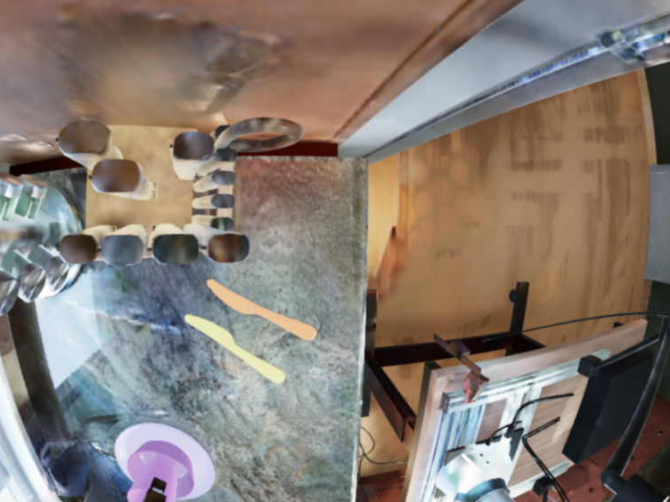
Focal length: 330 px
Operator: Tell me how far into the scene the orange knife near [243, 303] sits, measured from the camera. Give it in centimeters. Answer in JSON.
Robot: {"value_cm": 44.5}
Operator: In this picture, how far from the camera is point [139, 146]? Give it in centimeters. Answer in JSON.
Robot: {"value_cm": 21.6}
Operator: Work out which of point [510, 291] and point [79, 141] is closer to the camera. Answer in JSON.
Robot: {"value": "point [79, 141]"}
Operator: Report the depth value at point [64, 198]. Give it in centimeters. Answer in JSON.
Robot: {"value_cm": 36.0}
